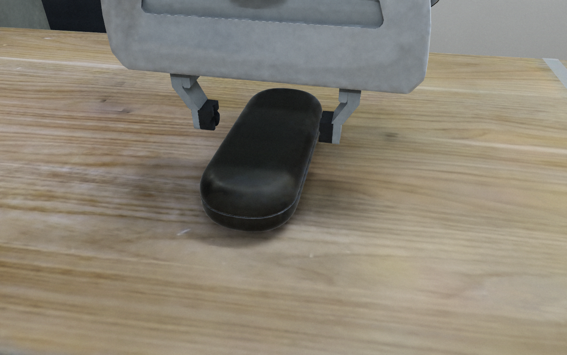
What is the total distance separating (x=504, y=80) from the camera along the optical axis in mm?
467

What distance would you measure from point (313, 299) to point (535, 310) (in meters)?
0.117

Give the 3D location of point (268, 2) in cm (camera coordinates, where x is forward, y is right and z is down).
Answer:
(24.6, -0.8, -10.0)

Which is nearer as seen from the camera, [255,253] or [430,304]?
[430,304]

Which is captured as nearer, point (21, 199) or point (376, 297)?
point (376, 297)

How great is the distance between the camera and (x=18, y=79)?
46.9cm

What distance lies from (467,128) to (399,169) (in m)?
0.098

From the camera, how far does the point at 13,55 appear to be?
52.8 centimetres

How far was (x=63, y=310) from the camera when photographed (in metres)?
0.227

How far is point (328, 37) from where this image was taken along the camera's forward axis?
24.8cm

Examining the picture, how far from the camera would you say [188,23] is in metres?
0.260

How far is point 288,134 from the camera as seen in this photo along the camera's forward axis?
12.05 inches

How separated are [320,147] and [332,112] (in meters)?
0.058

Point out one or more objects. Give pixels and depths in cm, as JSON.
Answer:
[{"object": "black glasses case", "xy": [271, 125], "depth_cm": 31.6}]

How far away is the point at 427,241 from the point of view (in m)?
0.269

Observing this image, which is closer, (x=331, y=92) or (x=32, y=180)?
(x=32, y=180)

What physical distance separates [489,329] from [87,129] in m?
0.344

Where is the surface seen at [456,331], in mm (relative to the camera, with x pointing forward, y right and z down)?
(217, 87, 78)
